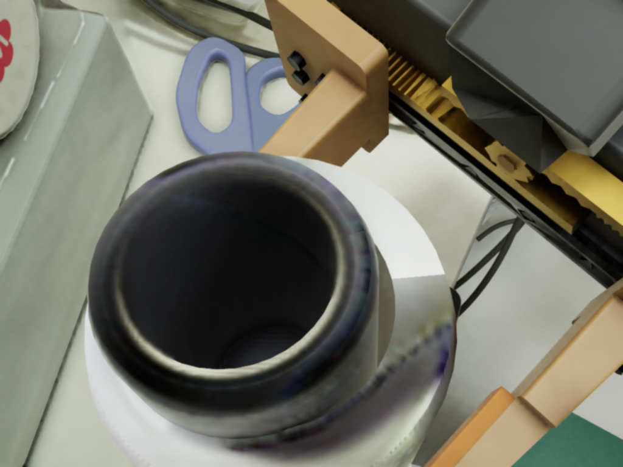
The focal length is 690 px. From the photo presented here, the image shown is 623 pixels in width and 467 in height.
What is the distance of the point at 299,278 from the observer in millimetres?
88

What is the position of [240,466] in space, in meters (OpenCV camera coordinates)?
(-0.007, 0.023, 0.069)

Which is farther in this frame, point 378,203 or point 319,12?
point 319,12

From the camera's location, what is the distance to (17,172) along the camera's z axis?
0.300m

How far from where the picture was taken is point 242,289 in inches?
3.71

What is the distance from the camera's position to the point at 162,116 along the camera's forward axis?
42.4 centimetres

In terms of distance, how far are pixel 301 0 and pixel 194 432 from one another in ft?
0.290

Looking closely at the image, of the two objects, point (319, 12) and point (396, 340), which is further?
point (319, 12)

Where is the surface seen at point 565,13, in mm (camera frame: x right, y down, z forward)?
(31, -27, 85)

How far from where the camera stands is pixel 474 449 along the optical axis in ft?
0.377

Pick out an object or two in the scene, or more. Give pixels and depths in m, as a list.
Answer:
- white cylinder [285, 280]: 0.091 m

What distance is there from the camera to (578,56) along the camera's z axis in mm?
84

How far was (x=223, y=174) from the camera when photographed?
0.066m

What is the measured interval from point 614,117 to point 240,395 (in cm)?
5.8

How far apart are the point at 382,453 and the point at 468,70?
0.052m

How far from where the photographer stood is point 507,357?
114.0cm

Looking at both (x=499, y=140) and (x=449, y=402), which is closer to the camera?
(x=499, y=140)

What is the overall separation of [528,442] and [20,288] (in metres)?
0.246
